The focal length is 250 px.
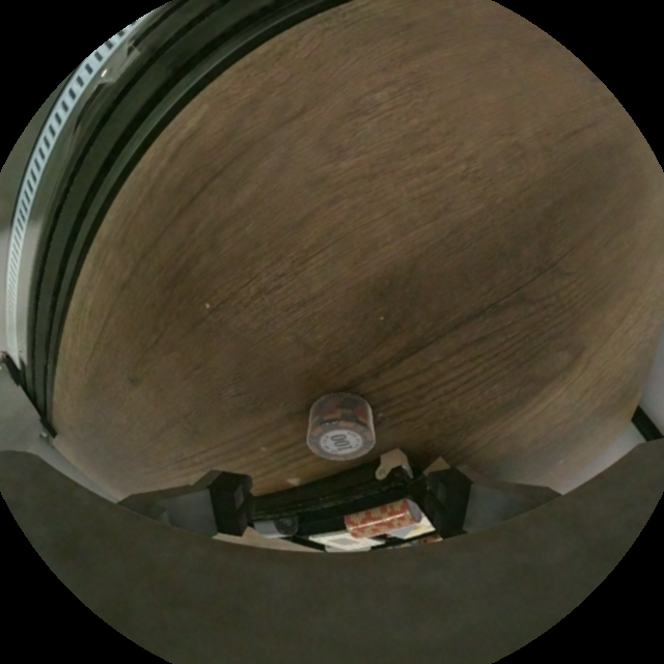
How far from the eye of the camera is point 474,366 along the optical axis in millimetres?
145

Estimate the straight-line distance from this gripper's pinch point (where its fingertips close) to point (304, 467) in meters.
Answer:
0.140

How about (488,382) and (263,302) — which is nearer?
(263,302)

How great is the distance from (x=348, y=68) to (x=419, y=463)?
0.278 m

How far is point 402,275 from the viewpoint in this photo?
118 millimetres

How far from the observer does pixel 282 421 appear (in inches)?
6.68

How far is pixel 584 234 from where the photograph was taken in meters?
0.097

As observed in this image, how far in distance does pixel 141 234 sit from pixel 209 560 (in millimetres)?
148

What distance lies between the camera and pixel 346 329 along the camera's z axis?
0.437 feet

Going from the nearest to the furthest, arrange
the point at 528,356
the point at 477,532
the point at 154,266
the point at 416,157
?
the point at 477,532, the point at 416,157, the point at 154,266, the point at 528,356

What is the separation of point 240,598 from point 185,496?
0.048m

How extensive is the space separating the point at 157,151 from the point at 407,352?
0.579ft

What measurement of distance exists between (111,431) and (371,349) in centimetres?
30.7

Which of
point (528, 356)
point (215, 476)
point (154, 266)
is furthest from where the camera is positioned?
point (528, 356)

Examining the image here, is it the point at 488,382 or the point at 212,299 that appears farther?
the point at 488,382

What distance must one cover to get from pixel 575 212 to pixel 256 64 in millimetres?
191

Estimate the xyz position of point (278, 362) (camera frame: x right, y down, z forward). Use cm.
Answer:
(-3.1, 1.8, 14.4)

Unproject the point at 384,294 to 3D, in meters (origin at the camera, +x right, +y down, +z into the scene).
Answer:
(0.026, -0.019, 0.123)

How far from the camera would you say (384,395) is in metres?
0.156

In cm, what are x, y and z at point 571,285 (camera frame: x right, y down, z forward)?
(16.0, -3.1, 11.4)

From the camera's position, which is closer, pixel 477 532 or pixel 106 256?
pixel 477 532

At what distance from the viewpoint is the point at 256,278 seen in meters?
0.120

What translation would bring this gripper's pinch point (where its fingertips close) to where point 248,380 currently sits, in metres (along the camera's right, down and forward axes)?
(-0.055, -0.027, 0.075)

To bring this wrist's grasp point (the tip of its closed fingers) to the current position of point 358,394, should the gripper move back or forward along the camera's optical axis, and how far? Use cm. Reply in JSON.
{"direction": "forward", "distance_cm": 7.9}

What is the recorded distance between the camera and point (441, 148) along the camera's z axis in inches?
3.42

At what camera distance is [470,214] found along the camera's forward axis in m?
0.101

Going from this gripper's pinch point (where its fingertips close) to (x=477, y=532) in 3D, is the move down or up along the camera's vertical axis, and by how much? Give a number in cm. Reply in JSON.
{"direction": "up", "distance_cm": 2.3}
